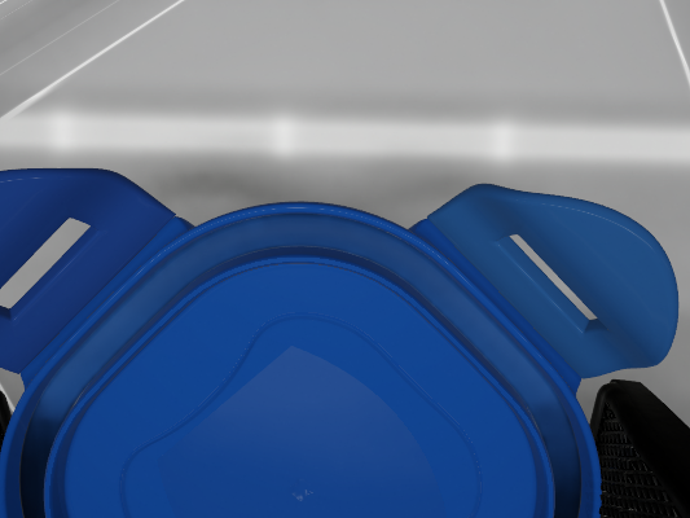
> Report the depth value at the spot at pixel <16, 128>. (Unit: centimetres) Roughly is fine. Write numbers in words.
fifteen centimetres
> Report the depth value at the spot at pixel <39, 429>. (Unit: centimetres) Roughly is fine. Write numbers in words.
eleven centimetres
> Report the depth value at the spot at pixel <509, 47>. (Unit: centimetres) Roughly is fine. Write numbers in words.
fifteen centimetres
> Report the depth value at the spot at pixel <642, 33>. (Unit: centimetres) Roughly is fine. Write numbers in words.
fifteen centimetres
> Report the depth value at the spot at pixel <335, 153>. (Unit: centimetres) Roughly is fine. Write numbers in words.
fifteen centimetres
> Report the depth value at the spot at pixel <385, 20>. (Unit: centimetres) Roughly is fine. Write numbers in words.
fifteen centimetres
